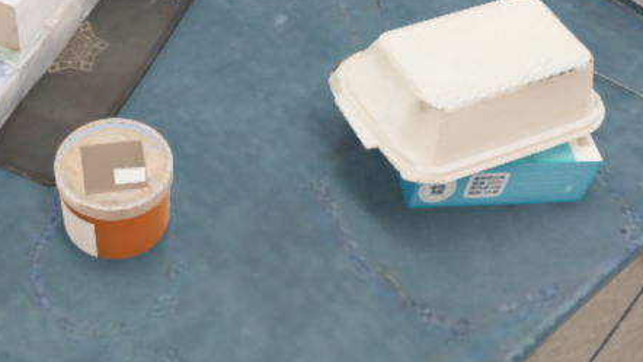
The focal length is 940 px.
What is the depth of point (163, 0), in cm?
88.4
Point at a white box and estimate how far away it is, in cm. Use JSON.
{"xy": [24, 6], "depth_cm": 75.0}
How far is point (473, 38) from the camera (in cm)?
69.1
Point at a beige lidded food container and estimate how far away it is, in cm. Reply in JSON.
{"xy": [447, 115], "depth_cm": 64.5}
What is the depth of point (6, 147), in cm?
76.0
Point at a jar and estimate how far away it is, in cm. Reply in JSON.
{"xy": [128, 237], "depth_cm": 67.7}
